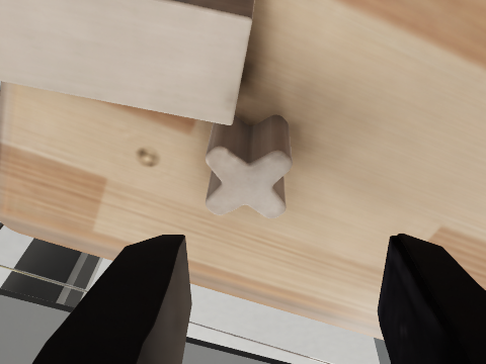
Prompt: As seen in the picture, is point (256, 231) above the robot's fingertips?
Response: Yes.

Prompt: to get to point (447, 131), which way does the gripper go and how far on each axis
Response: Reaching point (447, 131) means the fingers travel 60 mm right, 14 mm up and 60 mm forward.

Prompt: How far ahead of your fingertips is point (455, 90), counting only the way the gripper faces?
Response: The gripper's remaining advance to be level with point (455, 90) is 58 mm.

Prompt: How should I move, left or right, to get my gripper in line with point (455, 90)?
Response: Aligning the TCP with point (455, 90) requires a shift to the right.

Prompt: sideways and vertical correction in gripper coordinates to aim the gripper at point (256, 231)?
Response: To line the gripper up with point (256, 231) in its own frame, it should move 5 mm left and 32 mm down.

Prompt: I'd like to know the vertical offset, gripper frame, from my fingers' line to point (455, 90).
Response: In the gripper's frame, point (455, 90)'s up/down displacement from the approach line is 28 mm up.

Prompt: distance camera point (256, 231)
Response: Point (256, 231) is at a depth of 169 mm.

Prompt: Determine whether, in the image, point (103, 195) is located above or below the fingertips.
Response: In the image, point (103, 195) is above the fingertips.

